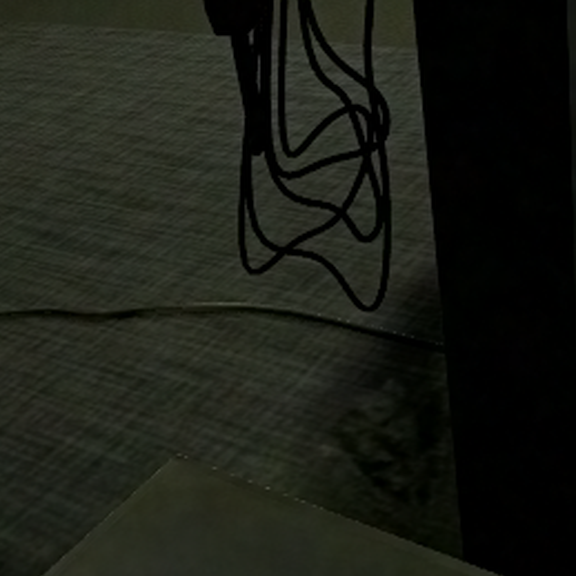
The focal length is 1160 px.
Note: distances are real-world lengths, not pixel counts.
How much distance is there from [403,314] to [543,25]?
3.157ft

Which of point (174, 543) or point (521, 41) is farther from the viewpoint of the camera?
point (521, 41)

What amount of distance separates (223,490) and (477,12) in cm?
28.9

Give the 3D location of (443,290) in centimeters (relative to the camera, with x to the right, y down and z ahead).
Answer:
(9.7, 0.1, 73.2)

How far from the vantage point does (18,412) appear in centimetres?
148.6

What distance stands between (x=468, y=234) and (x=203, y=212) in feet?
4.069

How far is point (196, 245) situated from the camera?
5.960 feet

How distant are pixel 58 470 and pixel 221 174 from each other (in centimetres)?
79.7

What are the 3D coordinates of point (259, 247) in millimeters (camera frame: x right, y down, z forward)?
(-45, -62, 1782)

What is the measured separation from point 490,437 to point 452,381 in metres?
0.047

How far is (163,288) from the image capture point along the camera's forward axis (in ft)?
5.627

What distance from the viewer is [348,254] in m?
1.726

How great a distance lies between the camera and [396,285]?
5.349ft

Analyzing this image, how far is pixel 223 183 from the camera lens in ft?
6.571

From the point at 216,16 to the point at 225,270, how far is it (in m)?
1.150

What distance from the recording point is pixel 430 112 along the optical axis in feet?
2.203

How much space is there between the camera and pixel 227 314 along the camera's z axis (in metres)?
1.625

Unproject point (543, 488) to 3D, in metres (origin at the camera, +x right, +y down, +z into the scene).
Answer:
(0.168, 0.131, 0.782)

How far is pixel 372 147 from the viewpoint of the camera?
0.621m
